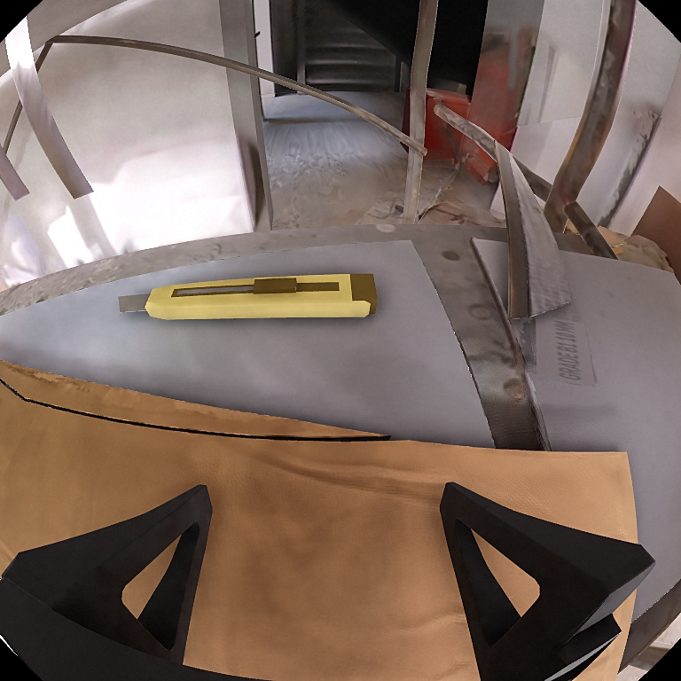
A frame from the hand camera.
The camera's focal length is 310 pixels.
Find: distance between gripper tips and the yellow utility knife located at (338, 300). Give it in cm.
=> I'd put it at 10.9 centimetres.
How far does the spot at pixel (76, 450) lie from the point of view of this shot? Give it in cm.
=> Depth: 11.5 centimetres.
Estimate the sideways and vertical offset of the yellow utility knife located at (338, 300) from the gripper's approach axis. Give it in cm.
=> It's 0.9 centimetres to the right and 6.2 centimetres up in the gripper's frame.
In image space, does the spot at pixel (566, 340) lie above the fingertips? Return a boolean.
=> True.
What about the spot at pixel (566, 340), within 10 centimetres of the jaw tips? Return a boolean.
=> False
